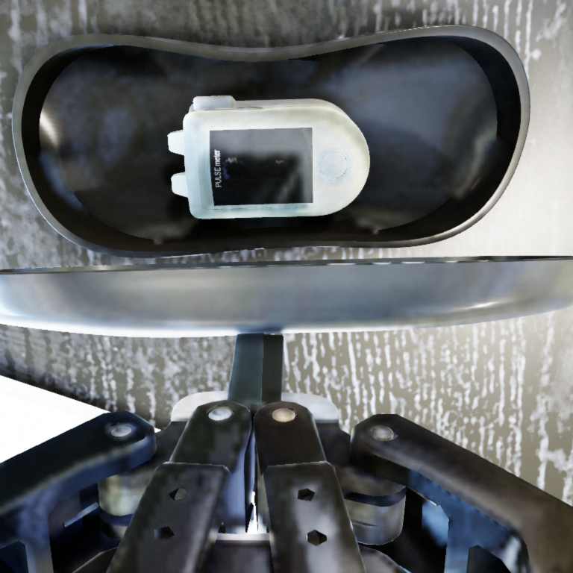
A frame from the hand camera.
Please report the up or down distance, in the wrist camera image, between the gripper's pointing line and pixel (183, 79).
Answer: up: 66 millimeters
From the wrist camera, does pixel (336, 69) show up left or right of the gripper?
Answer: right
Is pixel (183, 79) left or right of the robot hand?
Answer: left
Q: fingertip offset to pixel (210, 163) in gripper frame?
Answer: left: 17 millimeters; up: 44 millimeters; forward: 51 millimeters
